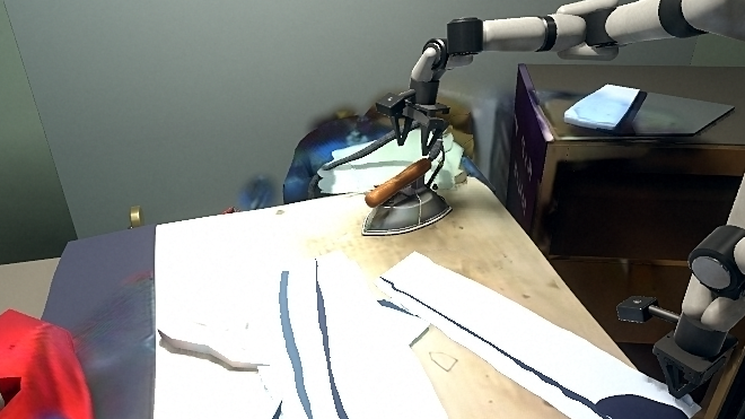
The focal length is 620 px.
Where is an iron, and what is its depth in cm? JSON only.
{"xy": [401, 201], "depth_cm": 128.1}
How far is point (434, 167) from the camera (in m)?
1.483
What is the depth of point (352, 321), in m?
1.033
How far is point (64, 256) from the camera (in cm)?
125.5
